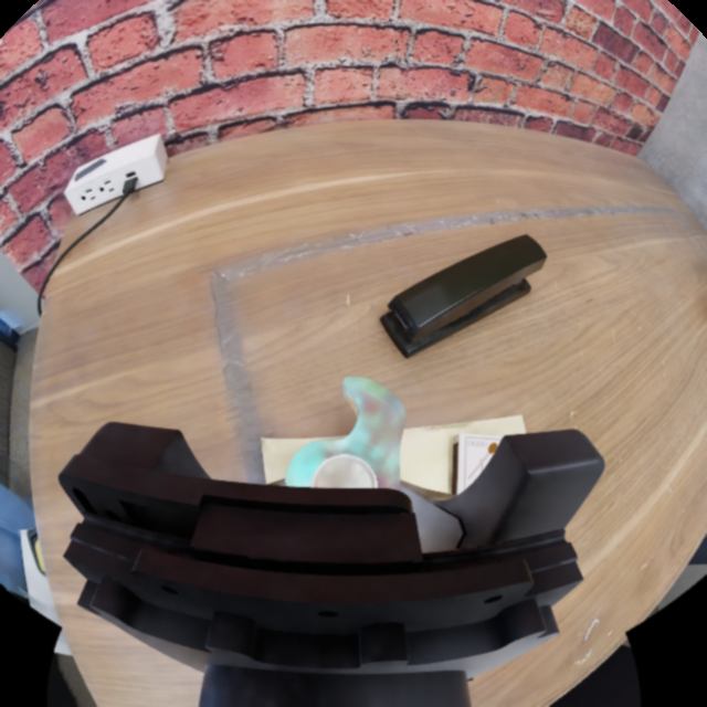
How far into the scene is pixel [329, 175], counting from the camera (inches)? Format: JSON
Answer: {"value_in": 13.5}
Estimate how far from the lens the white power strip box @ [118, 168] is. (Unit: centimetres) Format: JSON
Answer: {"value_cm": 28.2}
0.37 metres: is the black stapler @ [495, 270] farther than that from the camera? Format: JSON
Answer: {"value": false}
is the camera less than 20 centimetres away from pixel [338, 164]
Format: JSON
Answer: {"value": false}
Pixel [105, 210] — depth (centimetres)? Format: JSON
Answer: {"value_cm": 30.7}
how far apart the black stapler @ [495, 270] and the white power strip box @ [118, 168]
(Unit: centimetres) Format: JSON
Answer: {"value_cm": 43.2}
